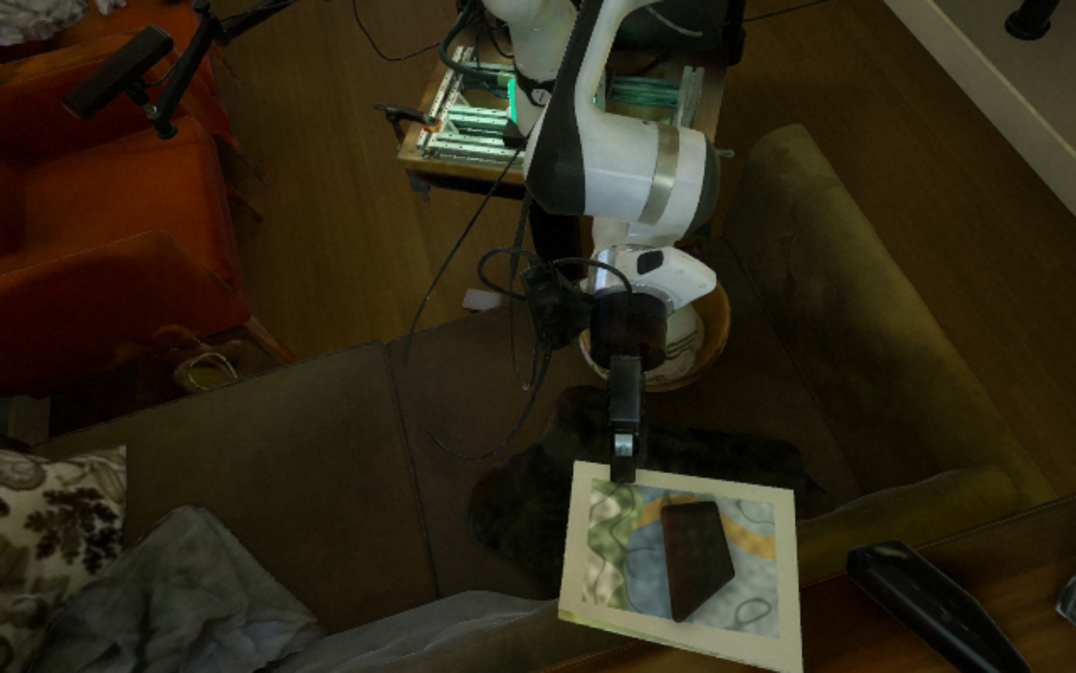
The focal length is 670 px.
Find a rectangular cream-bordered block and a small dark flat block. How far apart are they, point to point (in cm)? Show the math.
Rectangular cream-bordered block: pixel (626, 584), depth ≈ 53.7 cm
Small dark flat block: pixel (710, 564), depth ≈ 53.1 cm
Difference in the image plane ≈ 6.8 cm
Depth difference = 53.7 - 53.1 = 0.6 cm
Distance = sqrt(difference in the image plane^2 + depth difference^2) = sqrt(6.8^2 + 0.6^2) = 6.8 cm
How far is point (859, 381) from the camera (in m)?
1.156
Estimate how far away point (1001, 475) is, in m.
0.931
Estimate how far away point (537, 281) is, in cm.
61.3
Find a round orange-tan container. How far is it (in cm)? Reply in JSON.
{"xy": [703, 305], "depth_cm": 133.4}
